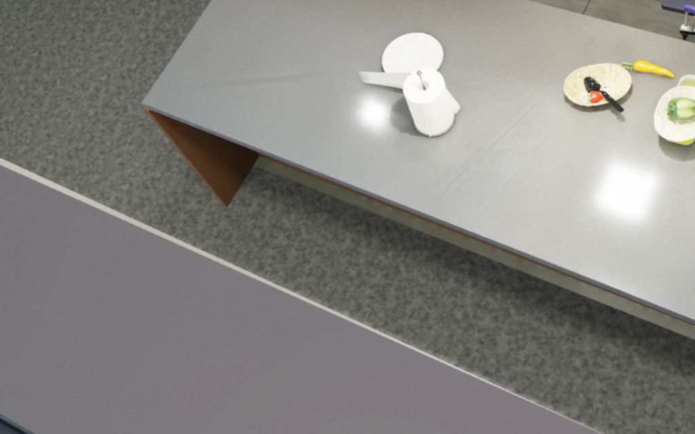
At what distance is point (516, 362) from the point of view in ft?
12.686

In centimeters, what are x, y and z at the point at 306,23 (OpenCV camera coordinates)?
(-16.3, -77.9, 377.3)

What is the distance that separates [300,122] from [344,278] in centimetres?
95.1

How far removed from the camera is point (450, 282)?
410.3 cm

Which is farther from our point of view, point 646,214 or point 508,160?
point 508,160

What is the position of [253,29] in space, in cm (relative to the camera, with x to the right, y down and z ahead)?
(-38.4, -76.6, 383.3)

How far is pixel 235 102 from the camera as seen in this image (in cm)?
368.8

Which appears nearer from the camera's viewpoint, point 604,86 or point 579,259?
point 579,259

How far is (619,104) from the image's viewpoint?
323.7 cm

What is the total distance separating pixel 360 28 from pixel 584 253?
1.299 meters

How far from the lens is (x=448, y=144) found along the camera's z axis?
131.75 inches

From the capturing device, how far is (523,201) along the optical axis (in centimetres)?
316.8

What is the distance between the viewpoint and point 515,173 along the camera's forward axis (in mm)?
3224

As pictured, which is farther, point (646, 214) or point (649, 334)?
point (649, 334)

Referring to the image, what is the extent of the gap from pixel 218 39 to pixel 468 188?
129.6 cm

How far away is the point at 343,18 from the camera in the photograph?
12.254 feet

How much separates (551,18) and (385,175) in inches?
33.88
